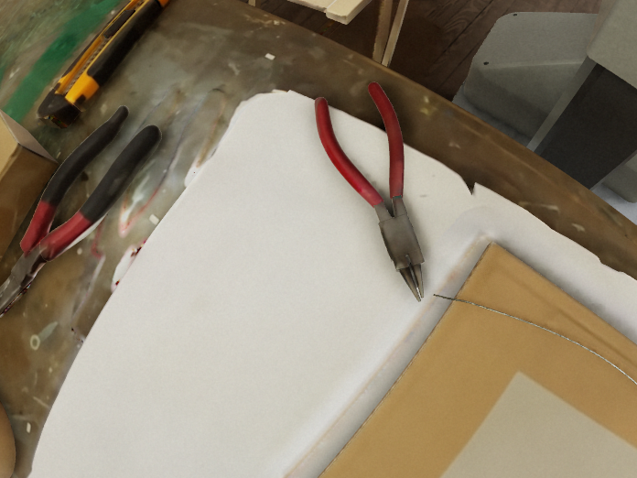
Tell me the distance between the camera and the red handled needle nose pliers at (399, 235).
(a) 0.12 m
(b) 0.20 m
b
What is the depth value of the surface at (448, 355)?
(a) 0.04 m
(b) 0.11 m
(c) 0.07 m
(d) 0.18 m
d
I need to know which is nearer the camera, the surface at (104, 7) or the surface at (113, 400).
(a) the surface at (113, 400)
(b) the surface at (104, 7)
a
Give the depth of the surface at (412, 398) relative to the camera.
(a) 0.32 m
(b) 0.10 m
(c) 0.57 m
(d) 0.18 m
d
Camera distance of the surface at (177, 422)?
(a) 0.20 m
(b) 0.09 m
a
